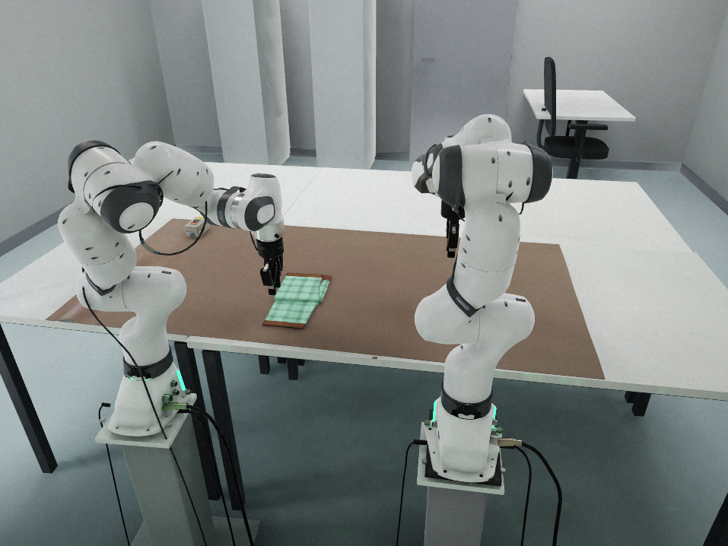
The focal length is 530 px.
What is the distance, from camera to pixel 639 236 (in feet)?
6.841

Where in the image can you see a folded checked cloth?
(290, 309)

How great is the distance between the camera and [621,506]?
1.883 m

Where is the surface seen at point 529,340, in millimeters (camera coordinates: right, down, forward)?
(460, 187, 1486)

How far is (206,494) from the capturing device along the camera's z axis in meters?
1.661

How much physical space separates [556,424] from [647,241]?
32.55 inches

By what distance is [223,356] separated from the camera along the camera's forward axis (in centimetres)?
265.4

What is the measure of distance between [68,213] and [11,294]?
92.4cm

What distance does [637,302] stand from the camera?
5.445 ft

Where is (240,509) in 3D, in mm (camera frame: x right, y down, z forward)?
(-437, 836, 1870)

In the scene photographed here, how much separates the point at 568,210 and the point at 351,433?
4.380ft

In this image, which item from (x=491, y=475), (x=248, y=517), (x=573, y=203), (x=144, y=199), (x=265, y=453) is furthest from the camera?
(x=573, y=203)

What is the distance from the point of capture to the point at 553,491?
6.358 ft

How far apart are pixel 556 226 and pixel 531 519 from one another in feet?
3.651

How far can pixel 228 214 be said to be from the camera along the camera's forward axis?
136.2 centimetres

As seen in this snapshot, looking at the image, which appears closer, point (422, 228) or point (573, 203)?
point (422, 228)

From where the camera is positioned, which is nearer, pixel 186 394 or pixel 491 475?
pixel 491 475

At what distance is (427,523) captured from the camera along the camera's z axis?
1.344 m
